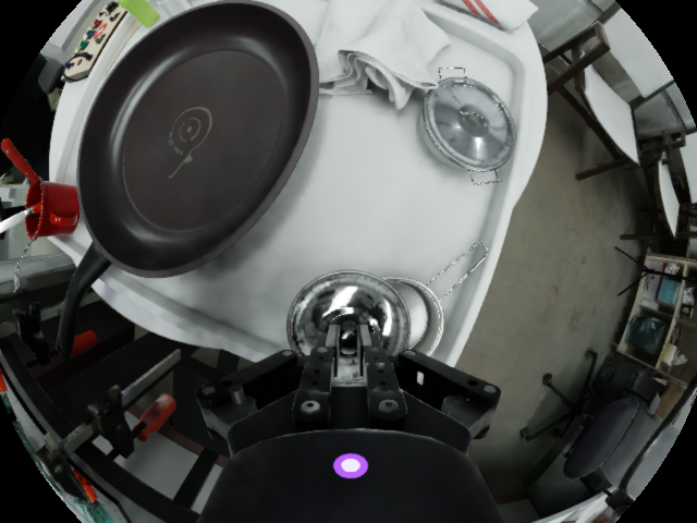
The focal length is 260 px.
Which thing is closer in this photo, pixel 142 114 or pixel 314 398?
pixel 314 398

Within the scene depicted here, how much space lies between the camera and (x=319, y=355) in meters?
0.126

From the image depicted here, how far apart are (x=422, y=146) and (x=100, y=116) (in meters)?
0.401

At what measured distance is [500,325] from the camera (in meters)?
1.028

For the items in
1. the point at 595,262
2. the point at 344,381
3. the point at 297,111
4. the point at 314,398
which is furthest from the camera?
the point at 595,262

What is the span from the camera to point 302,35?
6.42 inches

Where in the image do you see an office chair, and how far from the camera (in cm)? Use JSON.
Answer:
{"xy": [579, 412], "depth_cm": 88.9}

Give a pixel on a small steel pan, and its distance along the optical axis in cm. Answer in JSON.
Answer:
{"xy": [425, 317], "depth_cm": 25.1}

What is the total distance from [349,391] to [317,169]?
0.657 ft

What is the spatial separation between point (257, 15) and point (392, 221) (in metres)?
0.270

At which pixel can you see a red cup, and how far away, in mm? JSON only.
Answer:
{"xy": [60, 220], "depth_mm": 182}

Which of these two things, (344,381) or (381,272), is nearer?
(344,381)

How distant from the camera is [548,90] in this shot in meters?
0.658

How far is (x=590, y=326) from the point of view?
3.439ft

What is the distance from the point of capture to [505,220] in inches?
8.51

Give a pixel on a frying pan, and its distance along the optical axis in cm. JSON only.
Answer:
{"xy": [145, 138], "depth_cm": 22.1}

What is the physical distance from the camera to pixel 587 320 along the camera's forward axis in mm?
1043

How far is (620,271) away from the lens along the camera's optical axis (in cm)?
101.4

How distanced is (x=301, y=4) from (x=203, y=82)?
161 millimetres

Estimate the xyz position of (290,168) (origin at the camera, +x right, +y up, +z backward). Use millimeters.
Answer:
(-43, 69, -179)

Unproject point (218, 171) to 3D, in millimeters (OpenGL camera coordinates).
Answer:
(-133, 92, -229)
